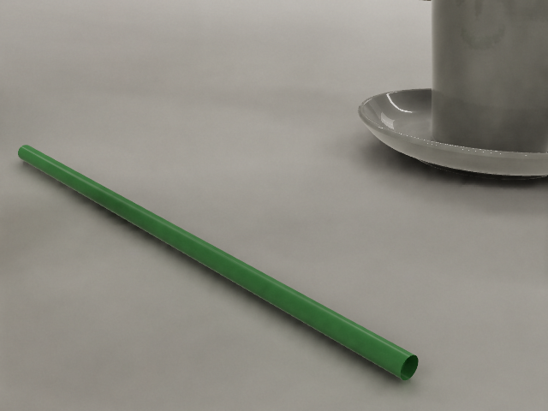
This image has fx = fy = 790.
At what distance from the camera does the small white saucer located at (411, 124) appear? The estimated depth of the small white saucer located at (411, 124) from the camera is 0.466 meters.
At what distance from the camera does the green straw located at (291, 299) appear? The estimated depth of the green straw located at (291, 299) from the camera is 0.256 meters.
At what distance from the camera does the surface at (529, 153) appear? The estimated depth of the surface at (529, 153) from the camera is 0.370 meters.
